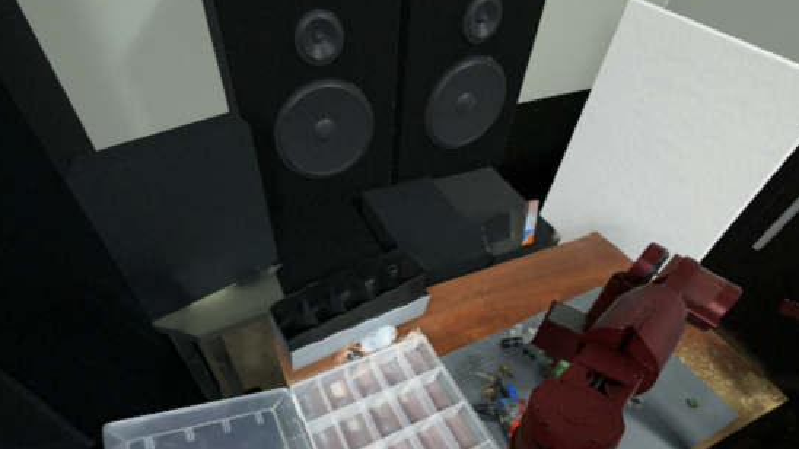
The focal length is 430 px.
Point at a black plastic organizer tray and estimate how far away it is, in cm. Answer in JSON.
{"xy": [338, 309], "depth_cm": 74.6}
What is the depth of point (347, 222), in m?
1.066
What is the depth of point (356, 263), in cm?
97.7
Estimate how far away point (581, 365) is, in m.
0.355
